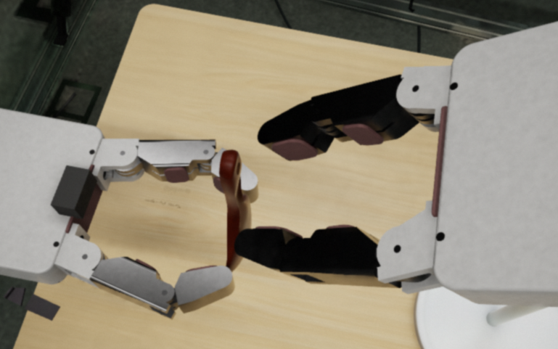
Q: How far back from the lens is the brown wooden utensil at (235, 204)?
A: Approx. 467 mm.
Q: Guess how far the spot at (274, 181) is from the lens.
A: Approx. 854 mm.
Q: What distance is the spot at (528, 346) from the camera at?
A: Approx. 745 mm.
Q: I'd like to know the distance between the brown wooden utensil at (235, 204) and the spot at (181, 258).
A: Approx. 372 mm.
Q: Is it the case that the spot at (308, 252) lies farther from the camera than the spot at (95, 21)?
A: No.
Q: How far into the scene is the spot at (64, 94), counting from the camera?
A: Approx. 1633 mm.
Q: Tell me if the spot at (181, 258) is nearer to the camera than 2000 mm.
A: Yes.
